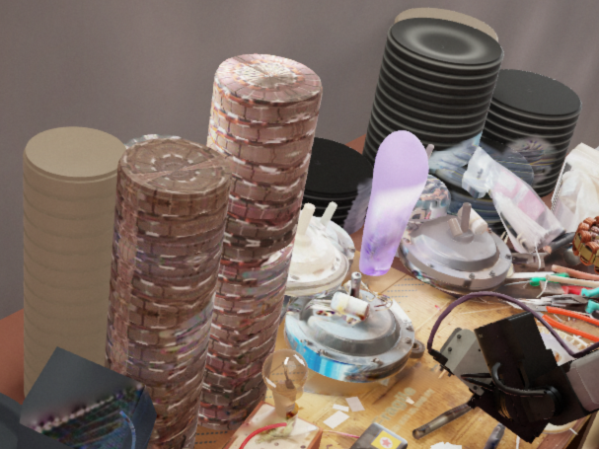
By what amount is the point at (577, 107) deeper than the grey fan motor @ (344, 335)? Reply in plain English.
Answer: Taking the grey fan motor @ (344, 335) as the reference, the point at (577, 107) is farther away by 492 mm.
The point at (378, 105) vs the point at (150, 437): is the first one nearer the camera?
Answer: Nope.
Tell me the distance from the viewpoint to the point at (162, 294). Reply in plain English.
Answer: The point at (162, 294) sits 1008 mm from the camera.
the depth at the point at (297, 141)? Reply in plain English.
Answer: The range from the camera to the point at (297, 141) is 1037 mm.
Tell me the distance between the grey fan motor @ (344, 335) and the point at (535, 402). Reply in plain English.
Answer: The distance from the grey fan motor @ (344, 335) to the point at (535, 402) is 331 mm.
What's the depth of the point at (535, 402) in this frame? Reply in plain English.
Answer: The camera is separated from the point at (535, 402) by 1074 mm.
How far does the camera sit from the point at (222, 195)? Reply in plain English.
Answer: Seen from the camera, the point at (222, 195) lies at a depth of 976 mm.
